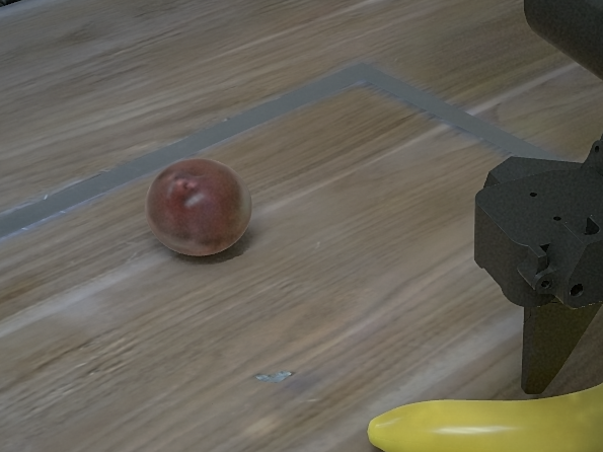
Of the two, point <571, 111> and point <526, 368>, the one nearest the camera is point <526, 368>.
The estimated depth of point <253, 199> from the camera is 854 millimetres.
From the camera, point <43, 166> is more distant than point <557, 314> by 210 millimetres.
